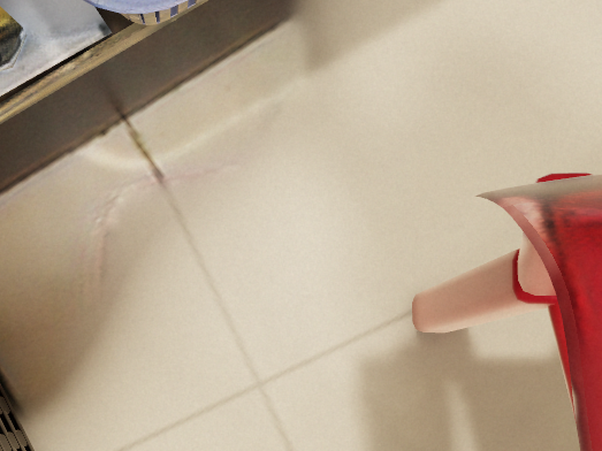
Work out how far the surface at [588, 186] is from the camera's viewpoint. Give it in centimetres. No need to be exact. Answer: 41
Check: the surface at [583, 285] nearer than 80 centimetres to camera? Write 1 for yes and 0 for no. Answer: 1
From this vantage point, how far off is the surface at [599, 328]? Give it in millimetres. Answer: 348
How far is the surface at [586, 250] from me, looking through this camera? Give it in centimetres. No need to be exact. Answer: 36
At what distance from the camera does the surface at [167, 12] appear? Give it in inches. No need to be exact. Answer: 26
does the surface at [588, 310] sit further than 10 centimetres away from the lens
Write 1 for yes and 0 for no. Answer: 1
